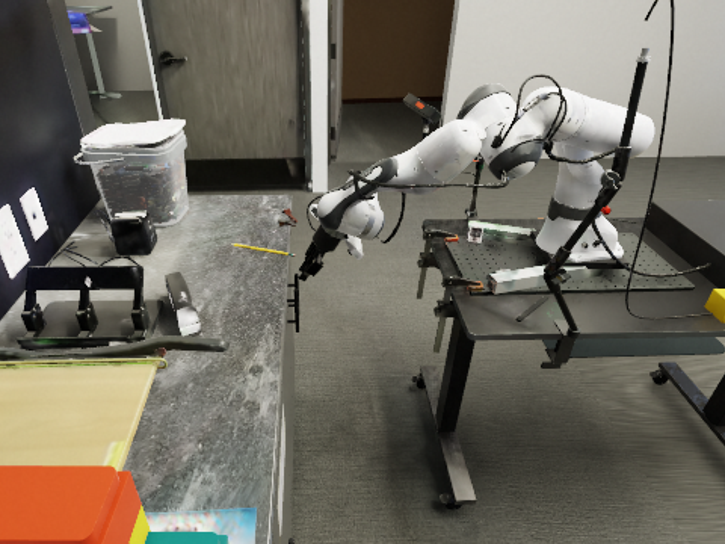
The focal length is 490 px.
The camera sees the black electric pencil sharpener located at <133, 236> at a depth of 1.24 m.
The 3D distance between the black electric pencil sharpener located at <133, 236> and the black hole punch located at <141, 325> comes to 0.35 m.
Of the point at <647, 231> and the black hole punch located at <141, 325>, the one with the larger depth is the point at <647, 231>.
The point at <691, 438> sits 1.97 m from the camera.
The distance between the lens and the point at <55, 207> is 1.27 m.
The point at <694, 256> lies at roughly 1.49 m from the camera.
